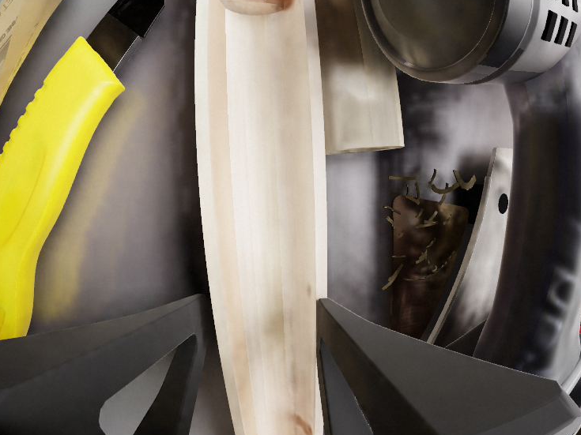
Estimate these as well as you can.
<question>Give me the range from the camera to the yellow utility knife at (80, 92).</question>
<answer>Around 66 mm.</answer>
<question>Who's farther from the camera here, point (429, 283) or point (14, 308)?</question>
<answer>It's point (429, 283).</answer>
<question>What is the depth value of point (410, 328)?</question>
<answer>The depth is 124 mm.</answer>
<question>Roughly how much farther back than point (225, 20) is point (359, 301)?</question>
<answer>by 37 mm</answer>
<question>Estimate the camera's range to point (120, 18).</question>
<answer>Estimated at 73 mm.</answer>
